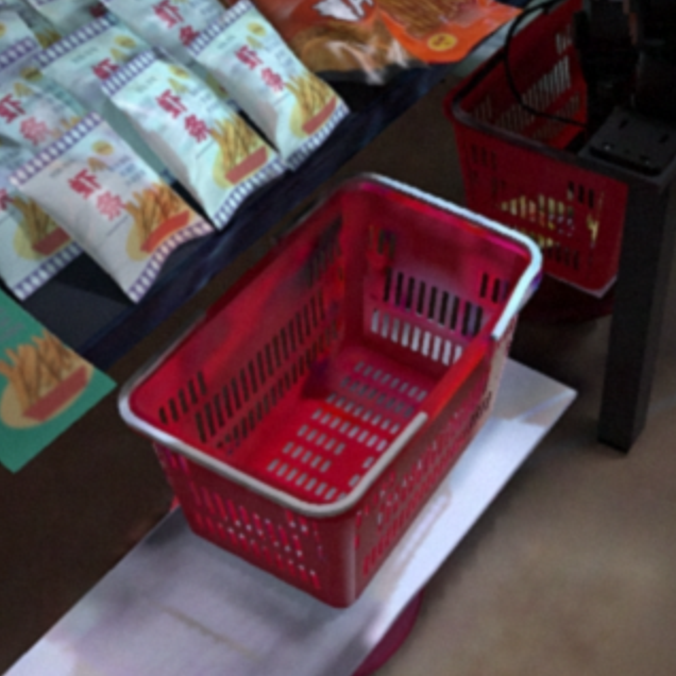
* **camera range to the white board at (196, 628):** 121.7 centimetres
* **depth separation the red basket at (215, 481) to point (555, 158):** 24.2 centimetres
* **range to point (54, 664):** 119.7 centimetres
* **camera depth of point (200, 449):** 110.5 centimetres
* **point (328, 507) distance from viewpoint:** 105.0 centimetres
